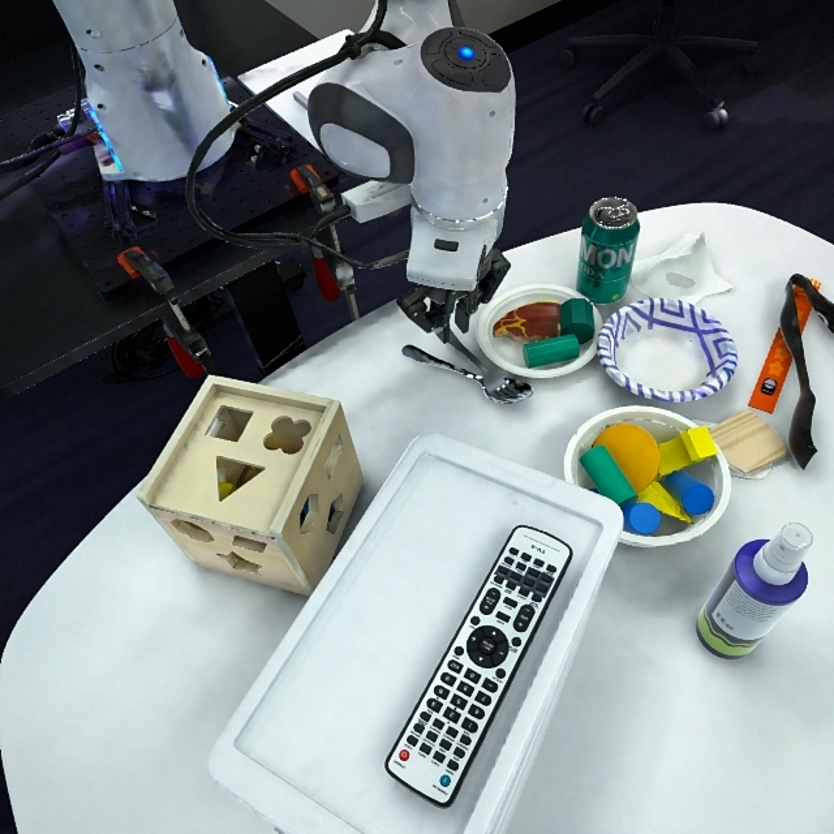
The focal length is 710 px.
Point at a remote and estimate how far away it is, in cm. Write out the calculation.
Pixel: (504, 644)
Edge pixels: (413, 793), (544, 531)
Size in pixels = sqrt((544 - 413)**2 + (793 - 531)**2) = 293 px
Actual size ~ 20.5 cm
Distance from the camera = focal length * actual size / size in pixels = 710 * 20.5 / 293 = 49.7 cm
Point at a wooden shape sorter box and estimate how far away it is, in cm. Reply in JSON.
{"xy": [207, 528], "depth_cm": 62.2}
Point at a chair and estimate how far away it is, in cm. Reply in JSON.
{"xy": [641, 59], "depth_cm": 233.8}
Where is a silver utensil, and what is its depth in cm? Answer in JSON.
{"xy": [494, 381], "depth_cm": 81.6}
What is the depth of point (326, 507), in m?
0.67
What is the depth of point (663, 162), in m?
2.23
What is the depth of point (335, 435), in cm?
65.7
